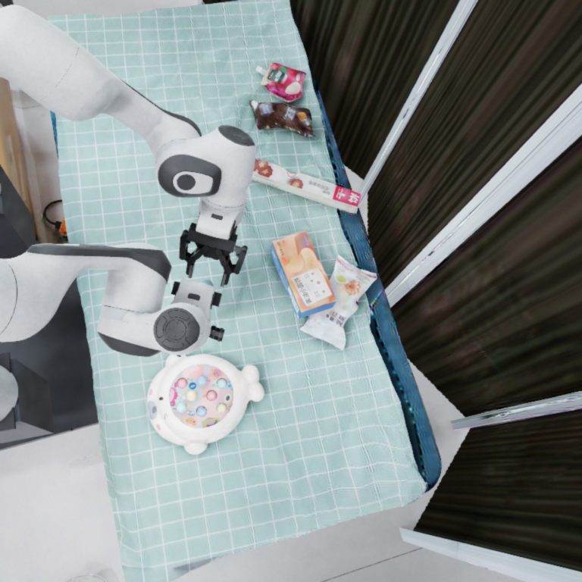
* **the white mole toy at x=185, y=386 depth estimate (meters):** 1.3
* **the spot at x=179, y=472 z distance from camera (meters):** 1.3
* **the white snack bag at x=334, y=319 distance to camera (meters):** 1.5
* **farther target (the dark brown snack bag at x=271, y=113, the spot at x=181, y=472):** dark brown snack bag at x=271, y=113
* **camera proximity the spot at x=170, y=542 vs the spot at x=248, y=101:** spot at x=170, y=542
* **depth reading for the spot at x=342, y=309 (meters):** 1.5
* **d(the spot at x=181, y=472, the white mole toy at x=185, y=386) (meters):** 0.2
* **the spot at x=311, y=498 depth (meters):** 1.4
